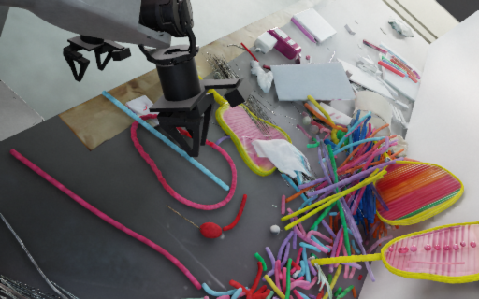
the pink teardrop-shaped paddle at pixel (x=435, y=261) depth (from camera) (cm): 67.5
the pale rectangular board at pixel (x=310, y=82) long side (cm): 18.1
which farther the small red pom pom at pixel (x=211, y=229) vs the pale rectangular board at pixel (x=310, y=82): pale rectangular board
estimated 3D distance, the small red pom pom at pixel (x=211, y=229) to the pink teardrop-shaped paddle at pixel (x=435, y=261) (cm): 32.7
